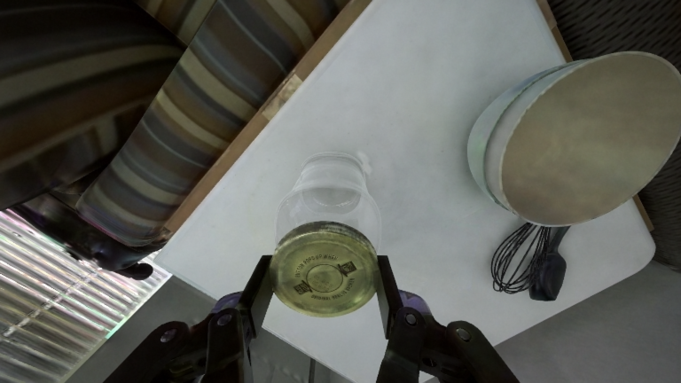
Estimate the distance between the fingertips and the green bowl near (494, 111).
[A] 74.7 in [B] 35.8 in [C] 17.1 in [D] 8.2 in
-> D
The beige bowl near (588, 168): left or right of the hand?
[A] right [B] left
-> A
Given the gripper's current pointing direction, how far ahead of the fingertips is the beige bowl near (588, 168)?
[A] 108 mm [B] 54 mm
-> A
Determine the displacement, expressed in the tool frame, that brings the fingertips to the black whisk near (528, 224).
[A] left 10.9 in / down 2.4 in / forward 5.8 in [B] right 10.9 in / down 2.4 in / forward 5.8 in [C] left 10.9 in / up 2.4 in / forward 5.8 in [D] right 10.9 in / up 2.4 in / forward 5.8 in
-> B
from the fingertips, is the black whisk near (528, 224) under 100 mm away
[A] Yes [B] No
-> B
